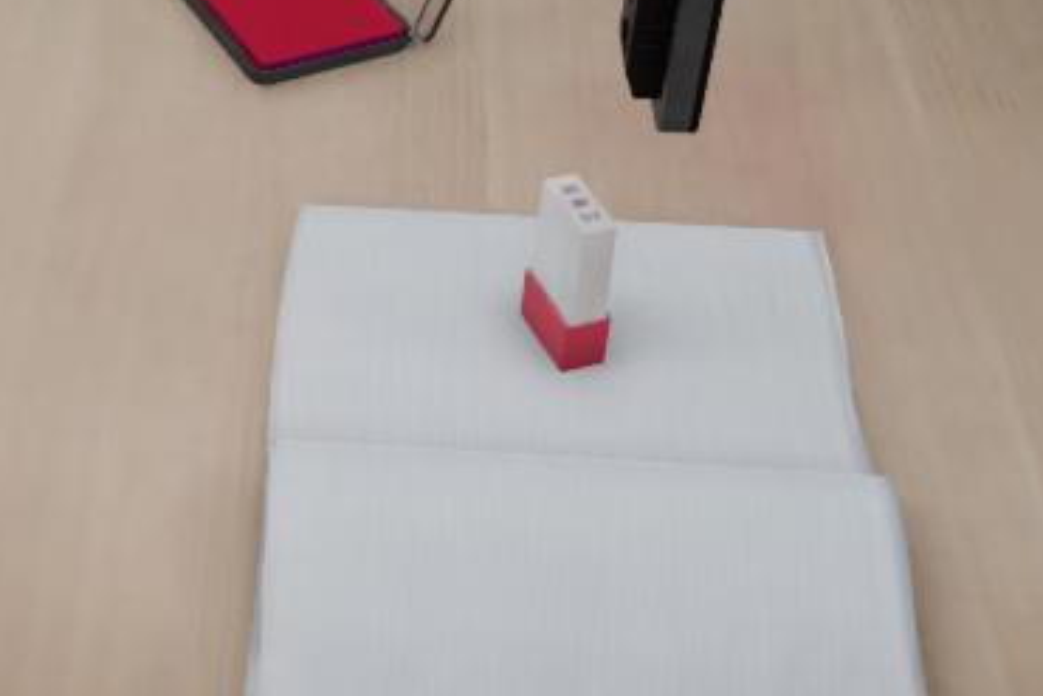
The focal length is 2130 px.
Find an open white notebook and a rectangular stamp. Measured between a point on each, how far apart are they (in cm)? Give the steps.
Open white notebook: pixel (514, 548), depth ≈ 70.1 cm
Rectangular stamp: pixel (573, 218), depth ≈ 76.1 cm
Gap in the image plane ≈ 11.5 cm
Depth gap = 76.1 - 70.1 = 6.0 cm
Total distance = sqrt(gap in the image plane^2 + depth gap^2) = sqrt(11.5^2 + 6.0^2) = 13.0 cm
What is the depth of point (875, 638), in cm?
68.2
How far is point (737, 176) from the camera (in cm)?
89.7
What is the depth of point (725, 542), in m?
0.701
